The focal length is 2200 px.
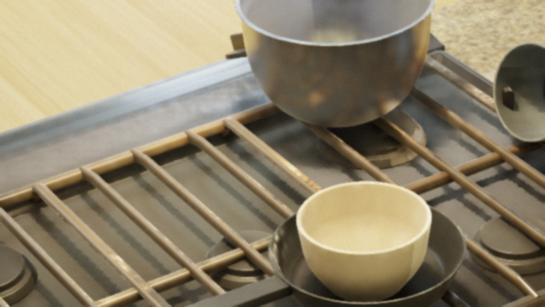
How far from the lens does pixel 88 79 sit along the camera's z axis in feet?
13.630

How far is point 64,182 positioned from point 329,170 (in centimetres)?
26.1

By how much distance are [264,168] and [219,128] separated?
0.066 meters

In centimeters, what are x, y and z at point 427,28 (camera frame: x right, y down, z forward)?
(15.1, -12.1, 213.6)

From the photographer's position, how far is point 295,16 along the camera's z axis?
7.385 ft

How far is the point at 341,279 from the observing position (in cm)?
187.0

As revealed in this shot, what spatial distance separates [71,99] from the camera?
13.426 feet

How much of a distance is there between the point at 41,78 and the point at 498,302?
231.6 cm

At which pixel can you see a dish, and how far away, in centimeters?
(348, 249), 195.4 centimeters

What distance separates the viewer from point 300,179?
2.095 metres

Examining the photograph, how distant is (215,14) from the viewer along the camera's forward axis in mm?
4359

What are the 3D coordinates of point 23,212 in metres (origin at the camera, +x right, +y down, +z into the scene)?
(-0.241, 0.057, 2.123)

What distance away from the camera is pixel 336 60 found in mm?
2082

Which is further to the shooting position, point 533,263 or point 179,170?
point 179,170

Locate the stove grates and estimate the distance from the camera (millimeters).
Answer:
(142, 158), 2141 millimeters

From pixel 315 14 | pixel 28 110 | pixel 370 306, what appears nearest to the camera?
pixel 370 306

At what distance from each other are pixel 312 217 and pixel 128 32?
2.420 meters

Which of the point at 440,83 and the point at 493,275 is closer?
the point at 493,275

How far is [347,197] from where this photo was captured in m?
1.947
